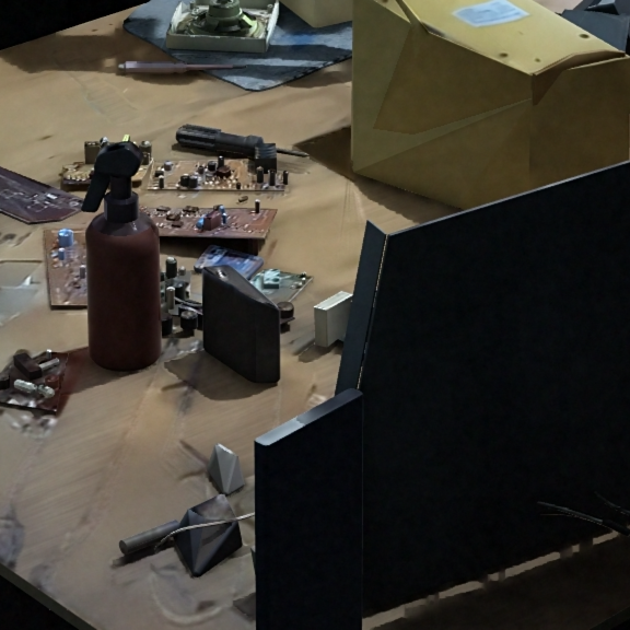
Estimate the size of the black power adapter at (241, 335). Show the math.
Real size: about 8.3 cm
Endpoints: (241, 274), (241, 375)
Size in pixels = 375 - 274 = 101 px
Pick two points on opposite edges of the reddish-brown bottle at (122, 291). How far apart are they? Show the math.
Real size: about 6.2 cm
Endpoints: (86, 292), (160, 290)
Size in pixels = sqrt((160 - 86)^2 + (292 - 290)^2) = 74 px
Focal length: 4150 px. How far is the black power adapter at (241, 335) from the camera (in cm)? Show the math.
Distance from the camera = focal length * real size / size in pixels = 4150 * 8.3 / 101 = 341.0 cm
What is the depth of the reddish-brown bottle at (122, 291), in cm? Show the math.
Distance from the camera = focal length * real size / size in pixels = 4150 * 6.2 / 74 = 347.7 cm
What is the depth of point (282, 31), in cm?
405.0
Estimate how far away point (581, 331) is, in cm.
306.6
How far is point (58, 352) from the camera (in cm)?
348.7
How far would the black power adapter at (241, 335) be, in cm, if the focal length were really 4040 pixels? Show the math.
Distance from the camera = focal length * real size / size in pixels = 4040 * 8.3 / 101 = 332.0 cm
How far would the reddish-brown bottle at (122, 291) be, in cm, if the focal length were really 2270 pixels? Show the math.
Distance from the camera = focal length * real size / size in pixels = 2270 * 6.2 / 74 = 190.2 cm
